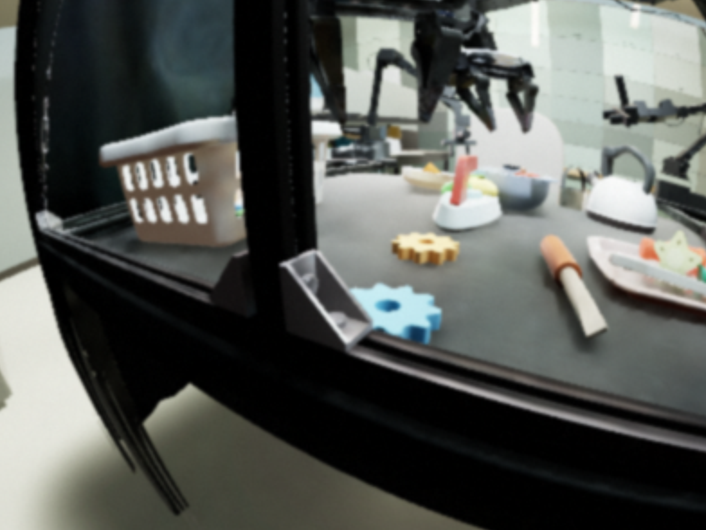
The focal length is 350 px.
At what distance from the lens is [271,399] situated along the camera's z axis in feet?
0.472

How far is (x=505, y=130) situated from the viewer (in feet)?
4.089

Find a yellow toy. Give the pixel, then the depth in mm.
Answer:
[409,247], 261 mm

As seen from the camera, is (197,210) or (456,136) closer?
(197,210)

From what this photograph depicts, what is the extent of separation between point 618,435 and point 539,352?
7.3 cm

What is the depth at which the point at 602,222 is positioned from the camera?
419 mm

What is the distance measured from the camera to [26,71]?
0.336 metres

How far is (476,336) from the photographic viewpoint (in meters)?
0.162

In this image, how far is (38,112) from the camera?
0.397 metres

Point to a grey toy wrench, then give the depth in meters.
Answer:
(669,276), 0.193 meters

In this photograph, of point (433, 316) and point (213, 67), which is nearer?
point (433, 316)

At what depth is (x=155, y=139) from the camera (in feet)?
0.833

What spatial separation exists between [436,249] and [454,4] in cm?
20.3

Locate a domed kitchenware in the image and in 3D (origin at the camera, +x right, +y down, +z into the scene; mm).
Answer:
[613, 208], at (369, -88, 399)

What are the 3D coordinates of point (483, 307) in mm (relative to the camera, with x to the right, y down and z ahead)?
(75, 23, 190)

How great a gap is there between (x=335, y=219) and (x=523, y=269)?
22.3cm

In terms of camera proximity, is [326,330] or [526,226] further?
[526,226]

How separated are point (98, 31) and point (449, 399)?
78.6 centimetres

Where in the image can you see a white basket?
[220,170]

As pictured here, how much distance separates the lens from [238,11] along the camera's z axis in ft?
0.321

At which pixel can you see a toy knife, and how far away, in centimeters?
(550, 251), 23.7 centimeters

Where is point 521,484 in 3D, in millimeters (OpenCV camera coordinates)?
(55, 69, 88)
